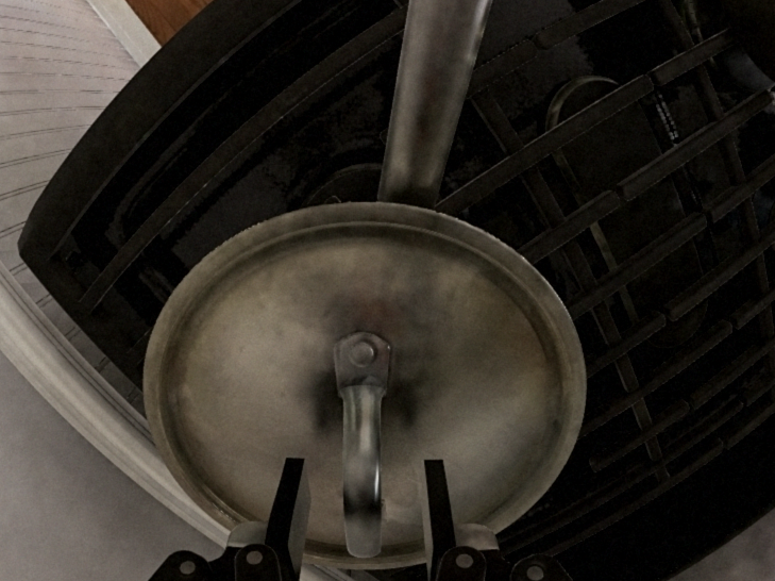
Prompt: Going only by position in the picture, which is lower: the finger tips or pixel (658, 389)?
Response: The finger tips are lower in the picture.

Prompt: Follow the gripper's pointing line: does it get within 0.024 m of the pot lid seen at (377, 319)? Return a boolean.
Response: false

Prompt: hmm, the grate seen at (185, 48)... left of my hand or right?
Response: Left, judging by the image.

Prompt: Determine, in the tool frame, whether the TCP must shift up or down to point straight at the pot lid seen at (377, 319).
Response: You'd move up.

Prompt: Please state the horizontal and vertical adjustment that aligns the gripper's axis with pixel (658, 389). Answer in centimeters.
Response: Aligning the claw with pixel (658, 389) in gripper coordinates takes 27.8 cm right and 9.5 cm down.

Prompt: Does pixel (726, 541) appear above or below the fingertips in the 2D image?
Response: Pixel (726, 541) appears below the fingertips in the 2D image.

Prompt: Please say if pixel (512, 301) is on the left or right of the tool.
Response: I'd say right.

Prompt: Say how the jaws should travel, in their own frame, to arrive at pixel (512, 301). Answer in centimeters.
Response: The fingertips will meet pixel (512, 301) after a gripper-frame move of 5.5 cm right, 5.3 cm up and 3.5 cm forward.

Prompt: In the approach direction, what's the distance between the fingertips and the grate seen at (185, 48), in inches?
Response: It's 4.8 in.

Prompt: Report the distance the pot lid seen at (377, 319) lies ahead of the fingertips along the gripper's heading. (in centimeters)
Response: Estimated 2.6 cm.

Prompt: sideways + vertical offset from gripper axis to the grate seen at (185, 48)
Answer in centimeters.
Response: The gripper should go 10.1 cm left and 17.1 cm up.

